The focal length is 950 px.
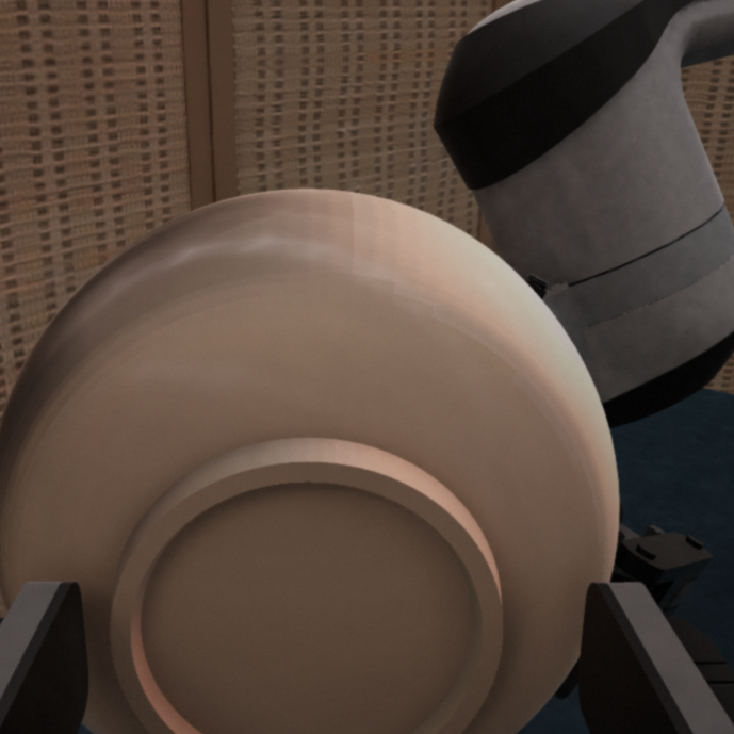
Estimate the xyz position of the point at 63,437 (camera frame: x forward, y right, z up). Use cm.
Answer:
(14.1, -4.6, -1.1)

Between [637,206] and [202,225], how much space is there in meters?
0.27

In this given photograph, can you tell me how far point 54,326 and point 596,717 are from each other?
10.4 cm

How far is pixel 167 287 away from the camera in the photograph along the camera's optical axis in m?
0.14

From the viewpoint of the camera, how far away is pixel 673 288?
15.46 inches

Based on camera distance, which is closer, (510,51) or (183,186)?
(510,51)

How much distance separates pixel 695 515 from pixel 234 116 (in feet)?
1.93

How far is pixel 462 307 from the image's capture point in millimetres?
145

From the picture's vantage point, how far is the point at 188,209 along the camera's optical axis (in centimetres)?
96.8

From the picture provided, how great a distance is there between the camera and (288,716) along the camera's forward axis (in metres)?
0.14

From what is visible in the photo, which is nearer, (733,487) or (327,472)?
(327,472)

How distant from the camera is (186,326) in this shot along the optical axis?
0.454 ft

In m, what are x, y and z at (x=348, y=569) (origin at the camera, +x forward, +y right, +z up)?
(0.137, -0.003, -0.029)

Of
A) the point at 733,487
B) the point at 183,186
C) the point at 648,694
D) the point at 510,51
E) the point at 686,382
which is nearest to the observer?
the point at 648,694

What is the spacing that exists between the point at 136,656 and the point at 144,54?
83.0 centimetres

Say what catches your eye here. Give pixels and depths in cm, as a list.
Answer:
- cream bowl (321,379): 13.5 cm

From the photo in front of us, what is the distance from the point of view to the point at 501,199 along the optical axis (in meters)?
0.41

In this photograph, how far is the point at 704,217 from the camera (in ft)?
1.30
